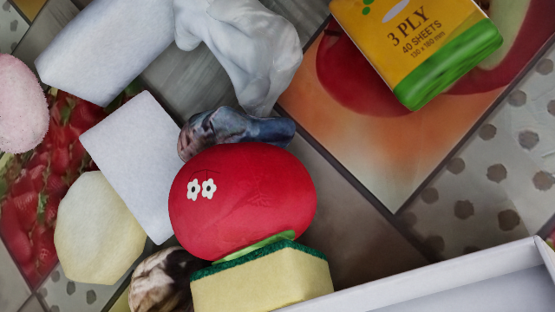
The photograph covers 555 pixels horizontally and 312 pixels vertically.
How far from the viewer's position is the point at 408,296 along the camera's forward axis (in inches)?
11.80

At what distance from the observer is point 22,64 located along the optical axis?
45.2 cm

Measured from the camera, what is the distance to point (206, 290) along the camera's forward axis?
12.56 inches

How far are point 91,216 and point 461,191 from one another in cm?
22.1

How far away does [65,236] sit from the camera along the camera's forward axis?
0.415 metres

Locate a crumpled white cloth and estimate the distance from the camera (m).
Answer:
[247, 36], 0.366 m

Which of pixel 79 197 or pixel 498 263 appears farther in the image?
pixel 79 197

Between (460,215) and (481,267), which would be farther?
(460,215)

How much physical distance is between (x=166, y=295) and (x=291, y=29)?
0.537 feet

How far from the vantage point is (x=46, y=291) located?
0.444 m

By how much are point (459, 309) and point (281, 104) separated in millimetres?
148

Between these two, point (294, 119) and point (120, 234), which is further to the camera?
point (120, 234)

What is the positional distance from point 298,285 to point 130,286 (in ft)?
0.408

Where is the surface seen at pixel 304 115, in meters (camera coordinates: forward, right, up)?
(0.364, 0.015, 0.022)

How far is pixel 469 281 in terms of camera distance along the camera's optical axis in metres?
0.288

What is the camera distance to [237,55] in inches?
14.37

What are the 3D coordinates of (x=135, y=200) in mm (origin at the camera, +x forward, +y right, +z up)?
(370, -78, -25)

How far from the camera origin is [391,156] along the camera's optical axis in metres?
0.333
